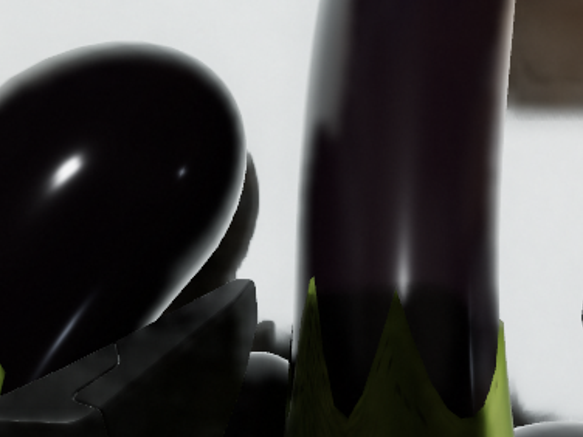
the spot at pixel (286, 22) depth beyond the purple eggplant at (427, 14) (centimeters) = 6.5
nearest pick (the spot at pixel (36, 149), the spot at pixel (577, 250)) = spot at pixel (36, 149)
depth of the spot at pixel (276, 338) (centimeters) = 16.2
lens-to-spot at pixel (180, 78) distance (centimeters) = 12.0
